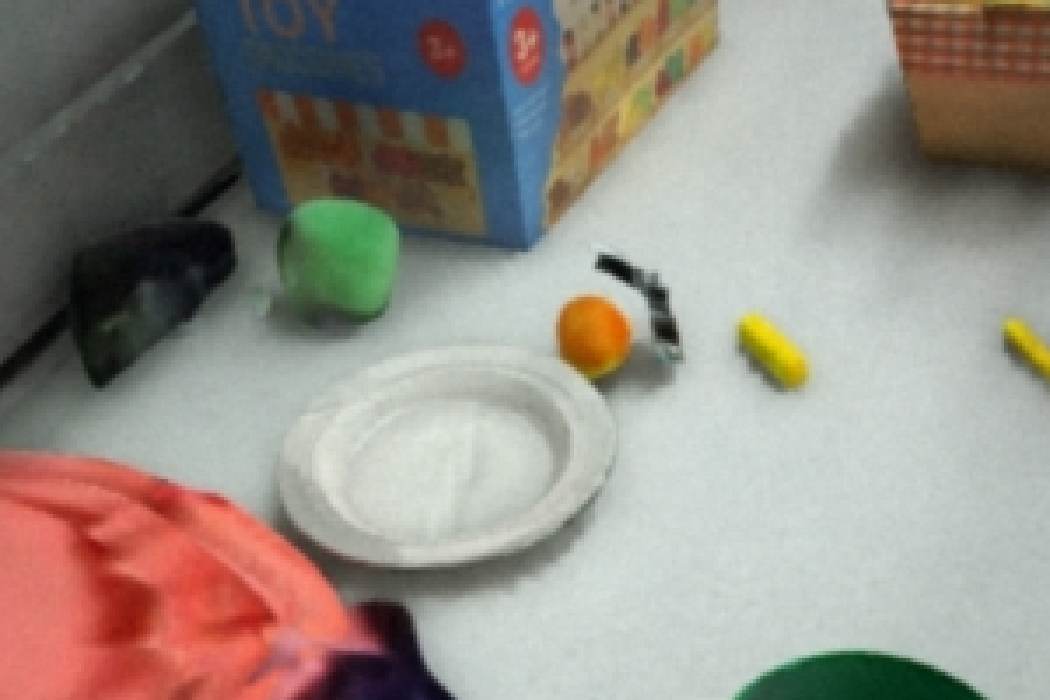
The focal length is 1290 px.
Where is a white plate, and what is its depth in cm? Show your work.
Location: (358, 460)
Edge pixels: (276, 491), (612, 424)
Size in pixels = √((612 - 276)² + (491 - 424)²) = 343 px
Physical size ≈ 15.2 cm
Distance from the camera = focal length × physical size / size in pixels = 1290 × 15.2 / 343 = 57.2 cm
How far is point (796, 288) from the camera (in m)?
0.656
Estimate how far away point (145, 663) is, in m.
0.479
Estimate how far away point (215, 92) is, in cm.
82.6
